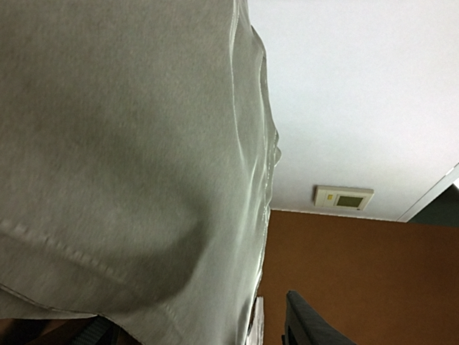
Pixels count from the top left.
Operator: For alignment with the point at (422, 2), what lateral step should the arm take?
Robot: From here, 19.7cm to the right.
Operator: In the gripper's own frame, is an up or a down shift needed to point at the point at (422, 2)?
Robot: The gripper should go up.
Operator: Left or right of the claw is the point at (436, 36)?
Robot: Right, no doubt.
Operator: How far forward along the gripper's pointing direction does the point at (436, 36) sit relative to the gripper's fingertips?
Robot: Approx. 26.7cm.
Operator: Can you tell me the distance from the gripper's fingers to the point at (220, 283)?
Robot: About 2.7cm.
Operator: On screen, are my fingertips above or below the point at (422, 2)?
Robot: The fingertips appear below the point at (422, 2) in the 2D image.
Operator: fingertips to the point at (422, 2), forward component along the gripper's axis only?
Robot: It's 24.1cm.
